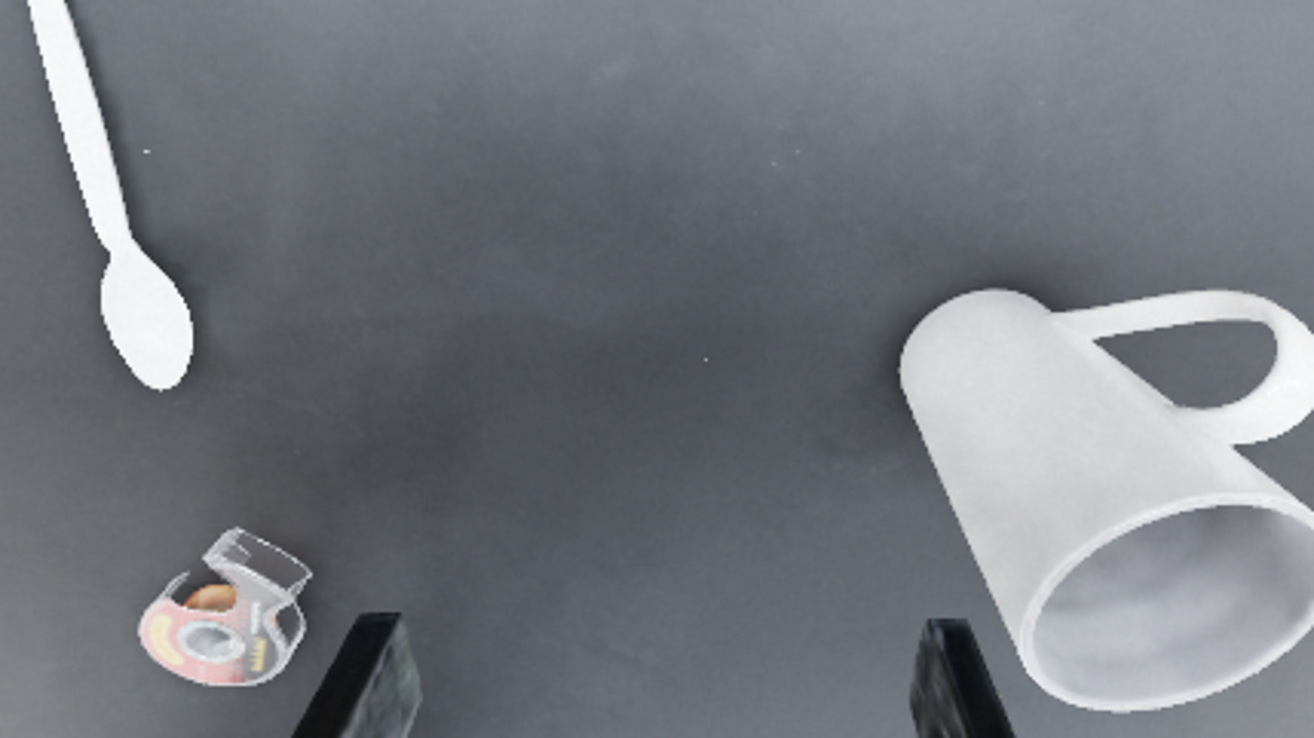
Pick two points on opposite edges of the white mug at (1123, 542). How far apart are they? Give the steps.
Physical size: about 12.5 cm
Edge pixels: (1108, 306), (1135, 710)
Size in the image = sqrt((1135 - 1108)^2 + (710 - 306)^2) = 405 px
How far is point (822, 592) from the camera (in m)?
0.36
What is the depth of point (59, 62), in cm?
22.1
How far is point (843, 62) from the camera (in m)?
0.24
